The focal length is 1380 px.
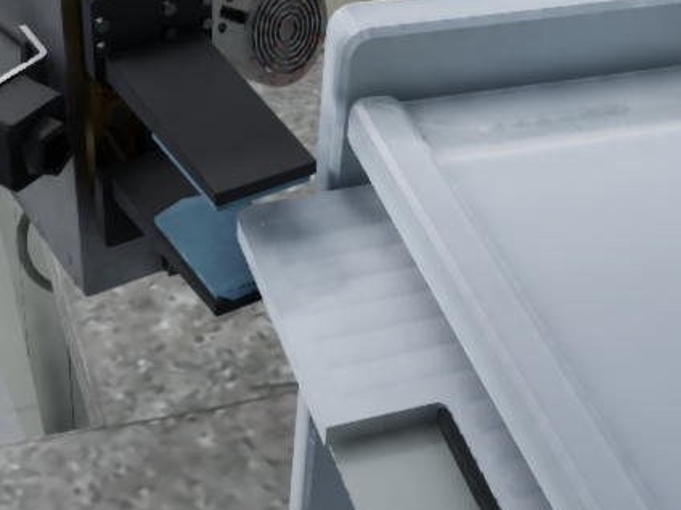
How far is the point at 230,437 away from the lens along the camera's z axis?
2.274ft

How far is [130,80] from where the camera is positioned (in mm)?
381

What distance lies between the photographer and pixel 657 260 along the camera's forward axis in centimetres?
33.2

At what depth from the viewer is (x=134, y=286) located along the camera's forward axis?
0.77 metres

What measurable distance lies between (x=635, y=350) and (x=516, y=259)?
0.04 m

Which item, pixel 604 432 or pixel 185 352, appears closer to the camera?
pixel 604 432

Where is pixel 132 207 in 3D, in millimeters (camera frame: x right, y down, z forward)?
(-62, -14, 410)

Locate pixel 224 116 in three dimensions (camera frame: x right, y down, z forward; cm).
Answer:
(-3.2, -3.8, 37.4)

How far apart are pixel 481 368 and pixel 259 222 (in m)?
0.09

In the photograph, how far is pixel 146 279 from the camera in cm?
77.6

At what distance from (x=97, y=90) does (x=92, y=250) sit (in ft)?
0.22

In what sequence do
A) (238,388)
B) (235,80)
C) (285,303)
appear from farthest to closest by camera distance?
(238,388) > (235,80) > (285,303)

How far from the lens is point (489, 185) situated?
350mm

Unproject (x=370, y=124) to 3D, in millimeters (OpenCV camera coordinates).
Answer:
(8, -34, 362)

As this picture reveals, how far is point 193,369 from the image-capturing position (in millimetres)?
726

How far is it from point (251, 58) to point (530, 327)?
0.46 m

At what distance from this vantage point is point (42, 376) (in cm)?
158.9

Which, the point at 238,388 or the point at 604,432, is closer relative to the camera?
the point at 604,432

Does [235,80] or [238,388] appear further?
[238,388]

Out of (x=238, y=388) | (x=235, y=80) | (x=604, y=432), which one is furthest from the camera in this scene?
(x=238, y=388)

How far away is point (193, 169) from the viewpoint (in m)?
0.36

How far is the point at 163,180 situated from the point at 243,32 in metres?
0.33

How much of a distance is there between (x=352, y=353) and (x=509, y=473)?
51 mm
